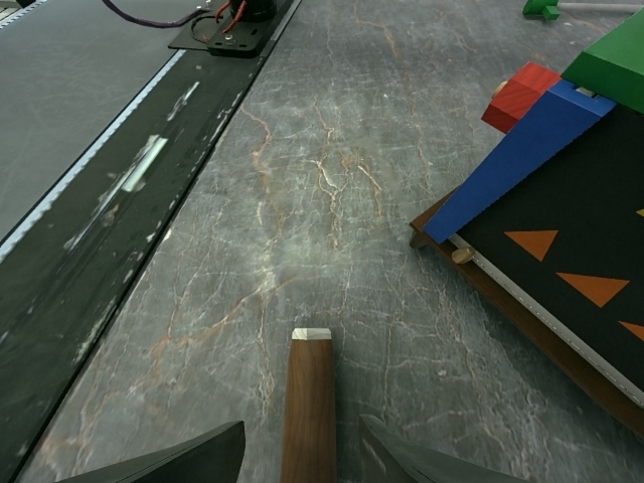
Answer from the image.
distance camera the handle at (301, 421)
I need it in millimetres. around 98 mm
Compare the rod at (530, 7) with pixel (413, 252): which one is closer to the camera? pixel (413, 252)
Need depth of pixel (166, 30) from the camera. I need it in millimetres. around 313 mm
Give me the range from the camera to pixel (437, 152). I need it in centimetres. around 19.6 cm
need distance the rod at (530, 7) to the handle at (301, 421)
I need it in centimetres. around 52.8 cm
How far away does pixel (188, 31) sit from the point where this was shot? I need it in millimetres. around 303 mm
